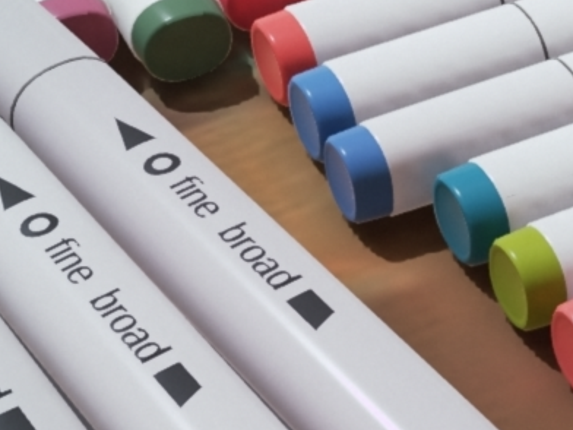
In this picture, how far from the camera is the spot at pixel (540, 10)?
29.3 cm
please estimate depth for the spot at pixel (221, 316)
23.3 cm
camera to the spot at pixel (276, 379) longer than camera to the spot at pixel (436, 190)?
no
